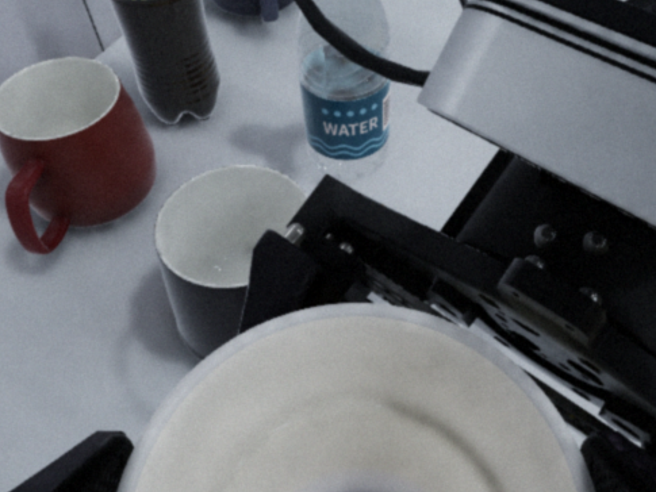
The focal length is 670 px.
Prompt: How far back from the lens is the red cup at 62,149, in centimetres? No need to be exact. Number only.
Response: 41

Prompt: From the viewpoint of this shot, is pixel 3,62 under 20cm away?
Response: No

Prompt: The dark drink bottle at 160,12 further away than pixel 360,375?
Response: Yes

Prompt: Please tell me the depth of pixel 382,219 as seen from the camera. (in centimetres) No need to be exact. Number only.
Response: 17

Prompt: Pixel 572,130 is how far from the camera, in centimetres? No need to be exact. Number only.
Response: 9

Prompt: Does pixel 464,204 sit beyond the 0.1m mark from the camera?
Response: Yes

